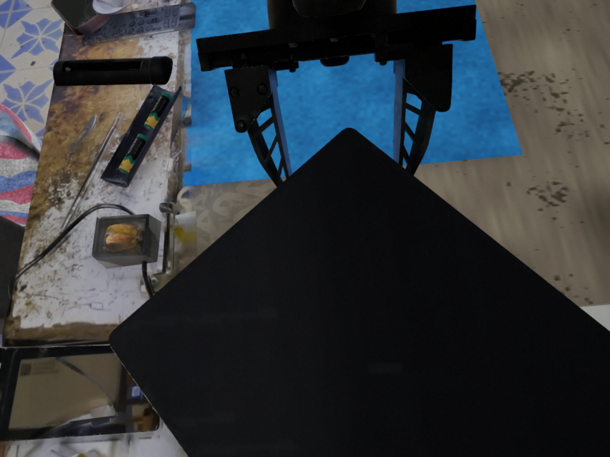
Does the grey remote keypad at (157, 24) appear deeper in the image than the small grey square block at (121, 235)?
yes
How far into the scene is the grey blade at (83, 133), counting from the camera? [metres] No need to be exact.
0.46 metres
Please determine whether point (413, 249) is closer to the camera than the long thin metallic rod at (108, 137).
yes
